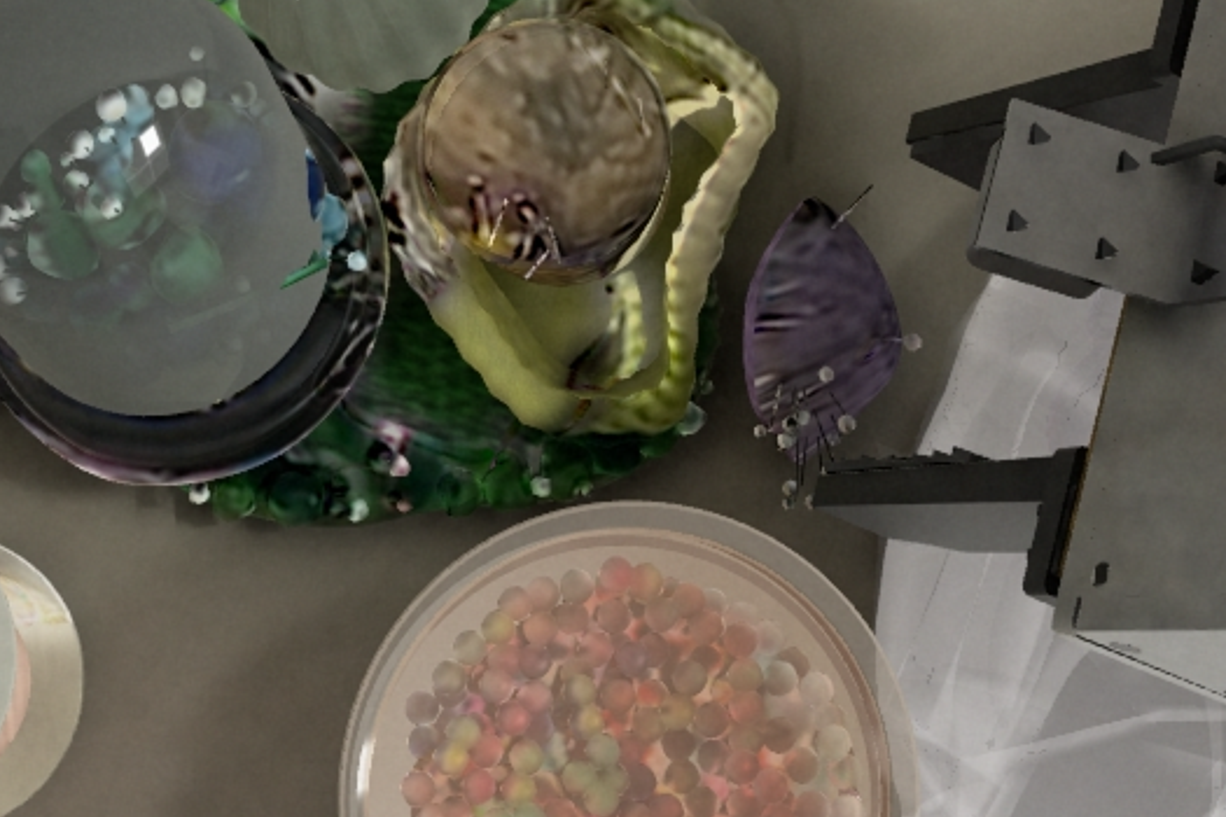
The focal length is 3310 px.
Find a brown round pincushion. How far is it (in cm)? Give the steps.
Position in the image: (580, 131)
Edges: (545, 19), (545, 284)
Apparent size = 284 - 19 = 265 px
Actual size ≈ 5.6 cm
Distance = focal length · actual size / apparent size = 3310 · 5.6 / 265 = 69.9 cm
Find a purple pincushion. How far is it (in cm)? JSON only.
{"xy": [813, 309], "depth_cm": 67.1}
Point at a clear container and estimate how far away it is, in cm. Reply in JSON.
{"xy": [197, 442], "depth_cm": 68.9}
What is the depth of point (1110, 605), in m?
0.55
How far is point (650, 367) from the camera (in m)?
0.70
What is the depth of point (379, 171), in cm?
72.1
